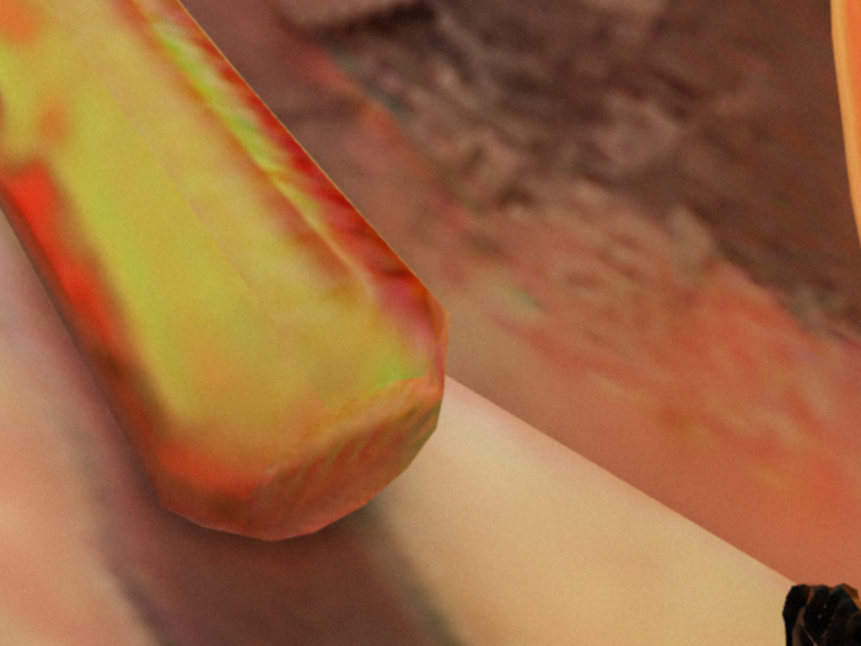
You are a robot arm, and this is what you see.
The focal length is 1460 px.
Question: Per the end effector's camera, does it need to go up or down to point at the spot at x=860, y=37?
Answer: Direction: up.

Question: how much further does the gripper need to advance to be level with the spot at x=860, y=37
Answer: 1.5 centimetres from the fingertips.

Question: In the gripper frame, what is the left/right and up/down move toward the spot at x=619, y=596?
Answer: Move 3.6 centimetres to the right and 3.3 centimetres down.

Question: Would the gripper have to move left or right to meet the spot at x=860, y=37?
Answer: Easy: right.

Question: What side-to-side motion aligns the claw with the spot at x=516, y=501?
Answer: Something like 2.6 centimetres to the right.

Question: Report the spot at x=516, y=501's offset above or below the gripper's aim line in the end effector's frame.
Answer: It's 2.7 centimetres down in the gripper's frame.

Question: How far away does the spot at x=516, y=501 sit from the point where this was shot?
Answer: Roughly 15.4 centimetres from the viewpoint.

